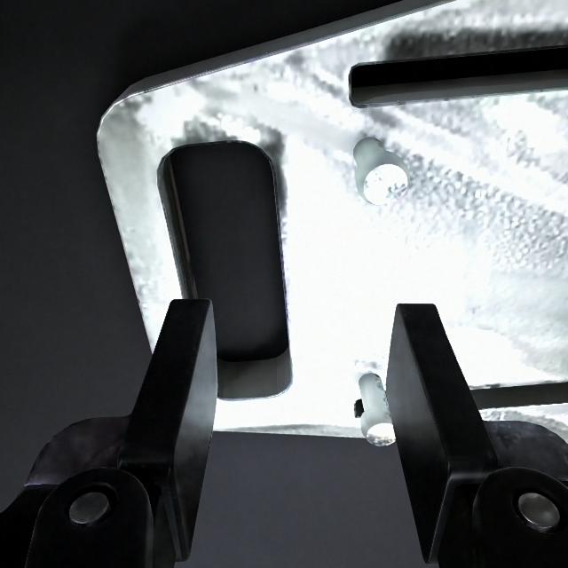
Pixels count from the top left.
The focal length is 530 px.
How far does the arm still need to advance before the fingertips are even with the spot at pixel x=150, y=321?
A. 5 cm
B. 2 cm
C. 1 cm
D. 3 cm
A
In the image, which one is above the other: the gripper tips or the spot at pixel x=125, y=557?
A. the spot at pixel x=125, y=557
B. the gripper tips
B
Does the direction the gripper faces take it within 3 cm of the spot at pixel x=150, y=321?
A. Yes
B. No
B
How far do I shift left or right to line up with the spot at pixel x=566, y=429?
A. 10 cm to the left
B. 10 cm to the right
B
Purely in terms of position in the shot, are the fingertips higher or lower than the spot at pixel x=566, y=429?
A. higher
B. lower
A
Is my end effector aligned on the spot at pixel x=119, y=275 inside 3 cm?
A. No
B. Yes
A
